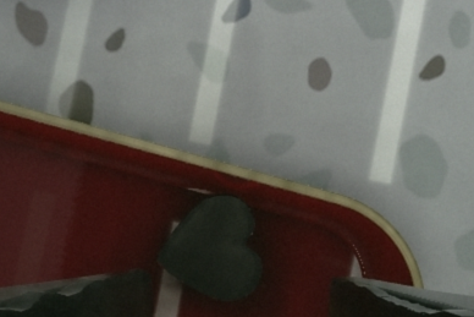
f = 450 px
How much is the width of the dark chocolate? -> 26 millimeters
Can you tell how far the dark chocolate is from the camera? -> 120 millimeters
